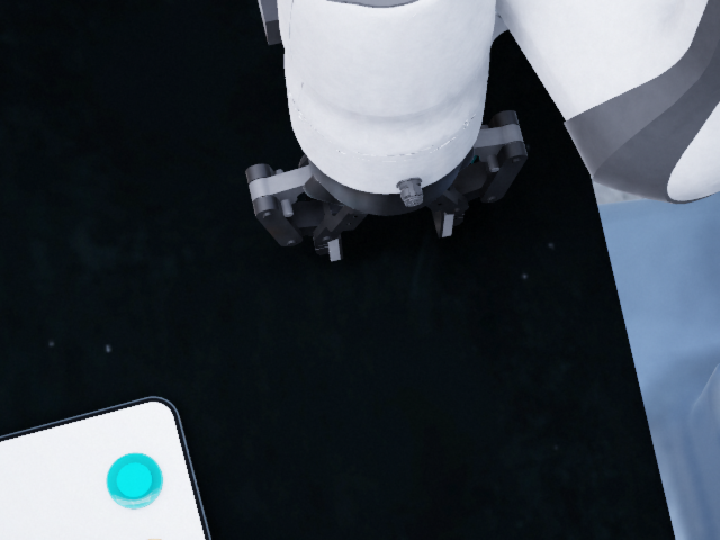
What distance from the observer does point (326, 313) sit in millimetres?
1078

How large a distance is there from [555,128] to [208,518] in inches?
11.39

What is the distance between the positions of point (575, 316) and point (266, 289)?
168mm

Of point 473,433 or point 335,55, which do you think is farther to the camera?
point 473,433

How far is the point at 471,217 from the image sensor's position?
1.09 meters

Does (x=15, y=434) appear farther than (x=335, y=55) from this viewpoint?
Yes

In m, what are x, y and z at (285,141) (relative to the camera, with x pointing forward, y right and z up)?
(1.111, -0.042, 0.072)

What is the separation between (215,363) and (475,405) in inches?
5.55

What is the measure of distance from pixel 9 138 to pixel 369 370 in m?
0.24

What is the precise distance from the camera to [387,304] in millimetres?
1079

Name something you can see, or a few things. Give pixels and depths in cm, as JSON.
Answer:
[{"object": "small teal disc", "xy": [132, 470], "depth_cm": 103.8}]

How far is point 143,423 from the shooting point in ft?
3.46

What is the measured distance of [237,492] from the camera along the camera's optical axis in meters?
1.05

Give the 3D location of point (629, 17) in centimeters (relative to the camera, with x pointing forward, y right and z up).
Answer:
(75.6, 10.2, 9.6)

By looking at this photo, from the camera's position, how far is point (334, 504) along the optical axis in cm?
104.3

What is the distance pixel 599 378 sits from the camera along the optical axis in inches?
41.88

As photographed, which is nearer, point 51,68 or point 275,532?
point 275,532

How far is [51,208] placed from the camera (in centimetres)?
110.0
